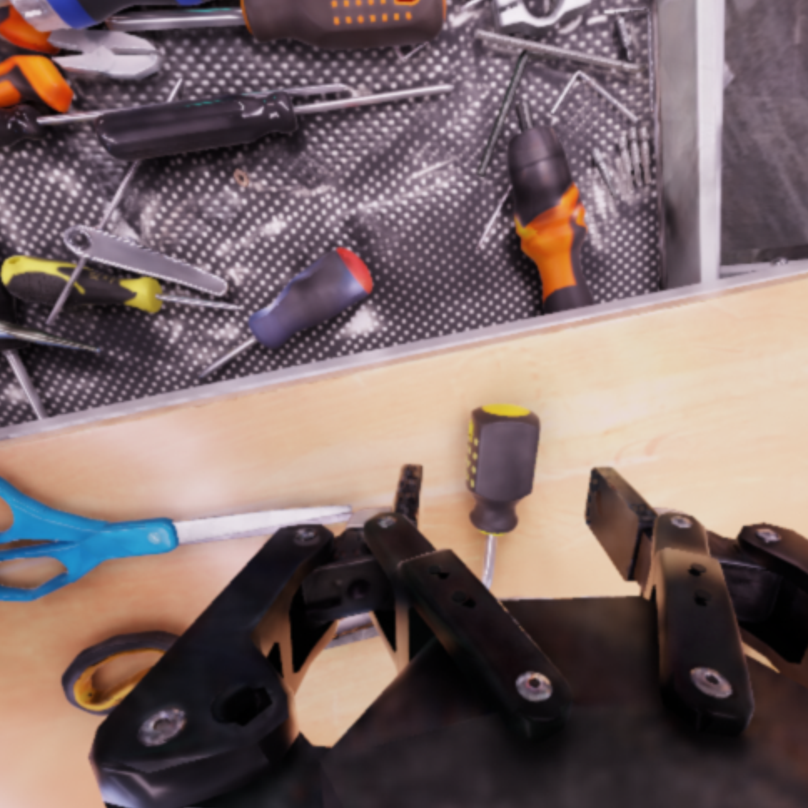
- L/R of the blue scissors seen at x=32, y=521 w.r.t. gripper: left
- end effector aim correction toward the open drawer seen at x=698, y=79: 0.12 m to the right and 0.17 m up
- distance from fingertips to the spot at x=531, y=287: 0.20 m
- the spot at x=116, y=262 gripper-relative location: 0.21 m to the left, 0.08 m up and 0.16 m forward
